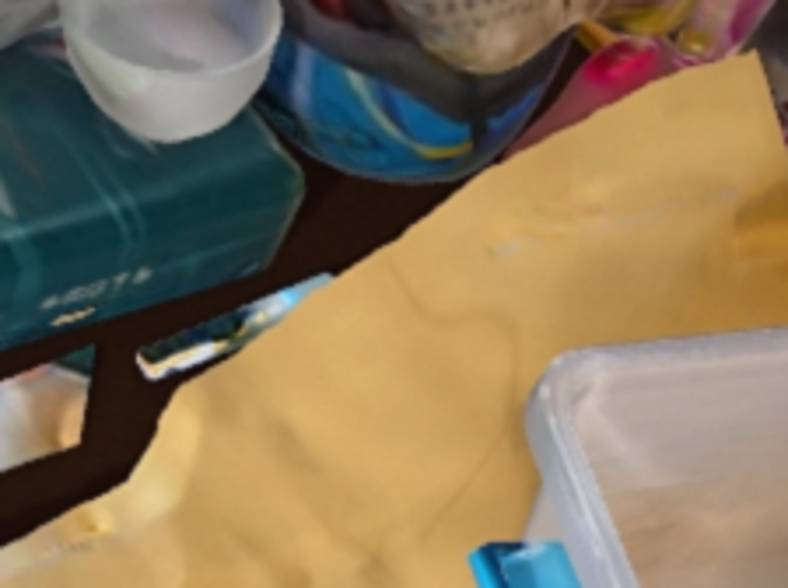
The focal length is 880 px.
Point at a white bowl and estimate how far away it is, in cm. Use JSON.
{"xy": [152, 64], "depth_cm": 43.7}
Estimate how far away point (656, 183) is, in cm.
49.0
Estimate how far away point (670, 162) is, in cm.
49.2
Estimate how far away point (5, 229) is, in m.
0.39
